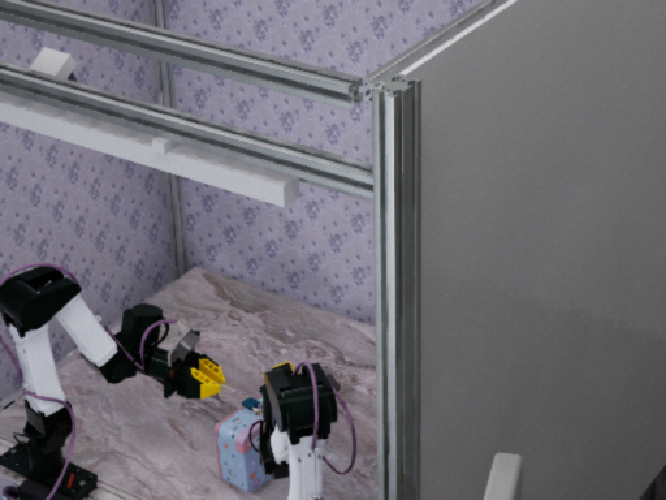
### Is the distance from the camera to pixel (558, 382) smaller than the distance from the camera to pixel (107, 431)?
yes

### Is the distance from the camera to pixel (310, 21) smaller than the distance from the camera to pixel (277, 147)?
no

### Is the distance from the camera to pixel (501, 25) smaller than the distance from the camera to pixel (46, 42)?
yes

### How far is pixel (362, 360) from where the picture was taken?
approx. 3.28 m

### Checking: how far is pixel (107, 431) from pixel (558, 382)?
approx. 1.03 m

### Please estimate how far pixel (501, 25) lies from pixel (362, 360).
approx. 1.42 m

